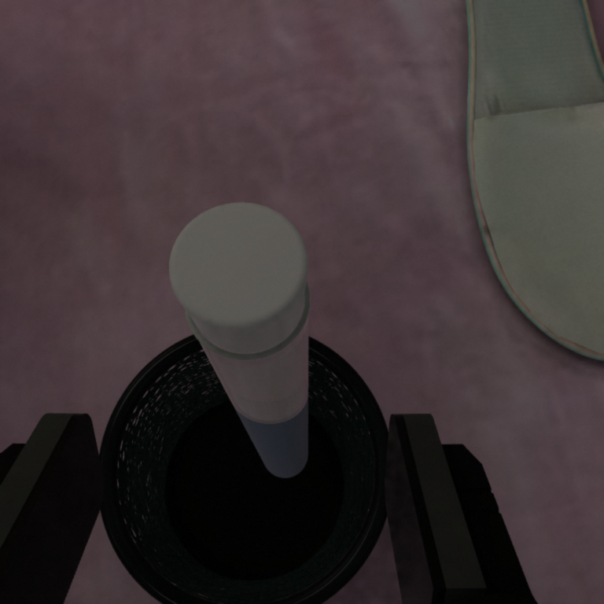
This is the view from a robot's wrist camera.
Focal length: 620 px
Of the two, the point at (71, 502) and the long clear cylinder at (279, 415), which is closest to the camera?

The point at (71, 502)

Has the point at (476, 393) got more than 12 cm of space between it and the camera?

Yes

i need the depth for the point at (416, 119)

35.2 cm

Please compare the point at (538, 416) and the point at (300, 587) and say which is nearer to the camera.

The point at (300, 587)

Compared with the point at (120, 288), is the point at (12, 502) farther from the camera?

No

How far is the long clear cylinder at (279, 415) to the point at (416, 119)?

25.7 cm

